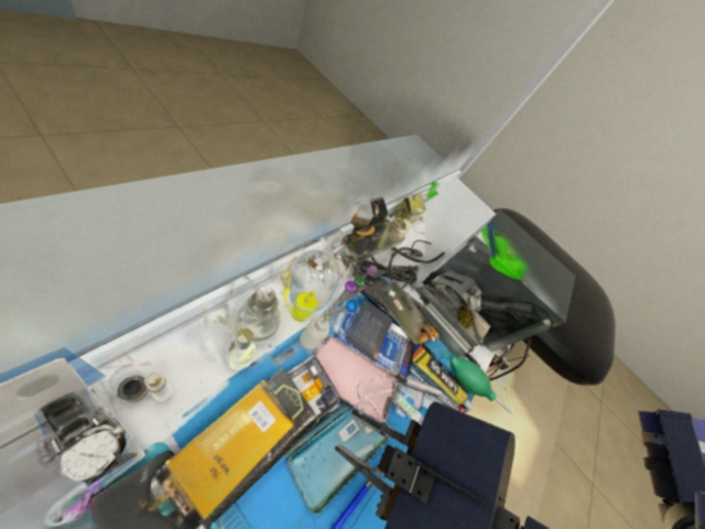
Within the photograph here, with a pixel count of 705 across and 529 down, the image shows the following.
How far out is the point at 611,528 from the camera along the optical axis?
1.30 meters

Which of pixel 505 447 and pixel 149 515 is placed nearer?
pixel 505 447

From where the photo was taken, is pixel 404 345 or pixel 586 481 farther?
pixel 586 481

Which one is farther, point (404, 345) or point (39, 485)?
point (404, 345)

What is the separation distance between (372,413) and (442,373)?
0.17 meters

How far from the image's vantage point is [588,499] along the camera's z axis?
4.385ft

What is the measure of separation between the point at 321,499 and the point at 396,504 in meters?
0.15

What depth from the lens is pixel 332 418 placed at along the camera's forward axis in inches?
16.08

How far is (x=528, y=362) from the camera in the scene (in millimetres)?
1711

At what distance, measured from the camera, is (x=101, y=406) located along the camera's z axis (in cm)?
26.5

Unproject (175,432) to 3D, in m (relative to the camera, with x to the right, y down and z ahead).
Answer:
(-0.223, 0.212, 0.339)

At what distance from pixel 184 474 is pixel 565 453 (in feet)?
6.26

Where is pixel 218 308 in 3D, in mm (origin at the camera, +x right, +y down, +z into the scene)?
(-222, 72, 445)

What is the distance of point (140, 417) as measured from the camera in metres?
0.34

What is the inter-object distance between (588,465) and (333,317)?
6.191 feet

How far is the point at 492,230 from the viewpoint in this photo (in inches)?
22.95

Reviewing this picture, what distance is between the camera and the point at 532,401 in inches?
60.79
